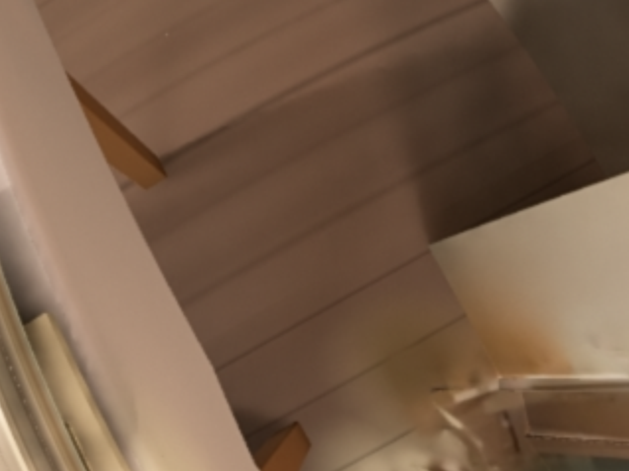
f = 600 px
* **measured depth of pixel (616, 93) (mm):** 944
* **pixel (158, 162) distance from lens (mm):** 1168
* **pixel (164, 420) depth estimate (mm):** 274
